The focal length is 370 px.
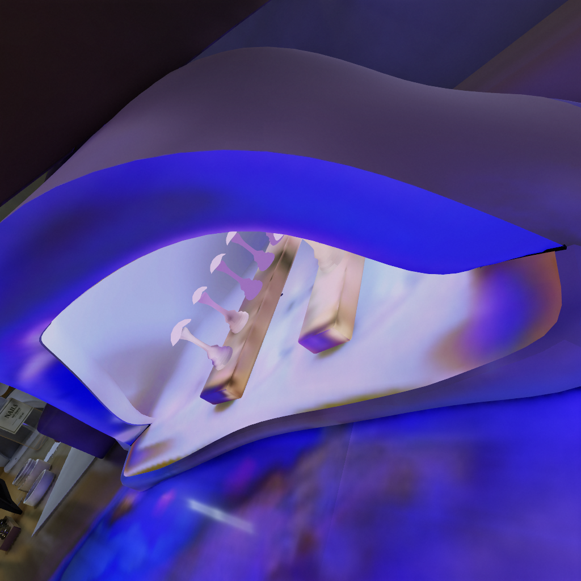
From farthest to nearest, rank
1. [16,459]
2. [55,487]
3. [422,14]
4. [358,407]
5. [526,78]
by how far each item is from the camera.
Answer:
[16,459] > [55,487] > [422,14] > [526,78] > [358,407]

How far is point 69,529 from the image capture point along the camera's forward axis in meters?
0.24

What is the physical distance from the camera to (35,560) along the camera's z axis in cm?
26.3

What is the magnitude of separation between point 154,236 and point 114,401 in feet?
0.44

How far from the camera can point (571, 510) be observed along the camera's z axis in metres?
0.06

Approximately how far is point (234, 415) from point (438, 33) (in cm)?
21.1

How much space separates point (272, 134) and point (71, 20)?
70 mm

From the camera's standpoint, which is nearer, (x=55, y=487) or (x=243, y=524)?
(x=243, y=524)

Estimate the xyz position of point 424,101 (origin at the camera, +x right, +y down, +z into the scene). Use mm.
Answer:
(29, -41, 79)

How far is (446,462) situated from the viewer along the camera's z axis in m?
0.08

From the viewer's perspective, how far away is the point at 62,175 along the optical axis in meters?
0.07

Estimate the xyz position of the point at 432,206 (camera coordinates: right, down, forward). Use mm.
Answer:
(25, -15, 66)

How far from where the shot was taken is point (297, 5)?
0.648 feet

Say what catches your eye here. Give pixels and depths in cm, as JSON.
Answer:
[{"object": "stand", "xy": [325, 329], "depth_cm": 11.2}, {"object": "white jar lid", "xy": [34, 496], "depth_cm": 37.0}, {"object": "white paper sheet", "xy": [61, 485], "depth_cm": 33.2}]

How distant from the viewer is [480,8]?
6.95 inches

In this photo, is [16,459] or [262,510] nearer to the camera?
[262,510]

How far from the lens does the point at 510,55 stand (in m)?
0.16
